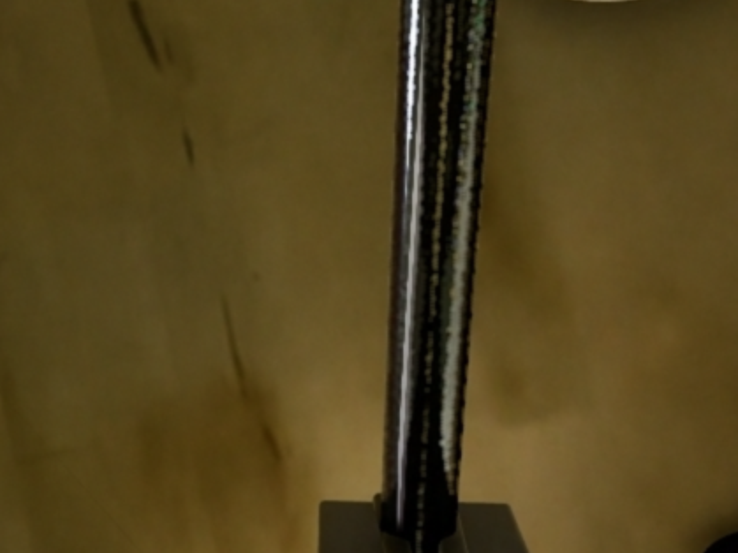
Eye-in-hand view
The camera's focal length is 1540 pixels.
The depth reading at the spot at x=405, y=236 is 10.2 centimetres.
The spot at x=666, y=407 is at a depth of 33.0 centimetres.
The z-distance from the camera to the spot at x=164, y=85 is 36.6 centimetres.
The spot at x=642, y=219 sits 33.3 centimetres from the camera.
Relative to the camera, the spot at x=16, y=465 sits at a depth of 37.4 centimetres.
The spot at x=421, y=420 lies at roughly 11.1 centimetres from the camera.
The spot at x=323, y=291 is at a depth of 35.3 centimetres.
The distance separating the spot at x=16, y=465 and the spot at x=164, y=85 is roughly 9.9 centimetres.
